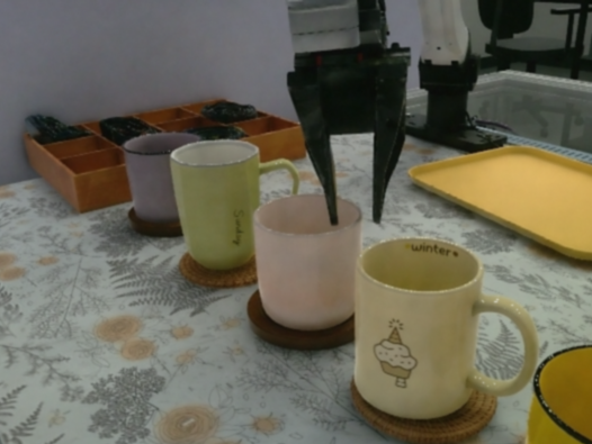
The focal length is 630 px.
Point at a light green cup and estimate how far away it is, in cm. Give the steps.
Position in the image: (218, 223)
Edges: (227, 139), (251, 257)
Apparent size = √((251 - 227)² + (257 - 139)²) = 120 px
Physical size ≈ 12.1 cm
Depth = focal length × physical size / apparent size = 630 × 12.1 / 120 = 63.5 cm
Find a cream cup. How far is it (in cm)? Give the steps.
Position in the image: (405, 363)
Edges: (354, 328), (536, 328)
Apparent size = 536 - 354 = 182 px
Physical size ≈ 11.2 cm
Depth = focal length × physical size / apparent size = 630 × 11.2 / 182 = 38.8 cm
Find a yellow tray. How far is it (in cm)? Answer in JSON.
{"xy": [588, 195], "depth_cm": 76.5}
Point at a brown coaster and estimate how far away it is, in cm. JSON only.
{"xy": [157, 229], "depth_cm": 70.9}
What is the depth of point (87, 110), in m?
1.008
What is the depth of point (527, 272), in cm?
60.6
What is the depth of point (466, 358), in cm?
40.4
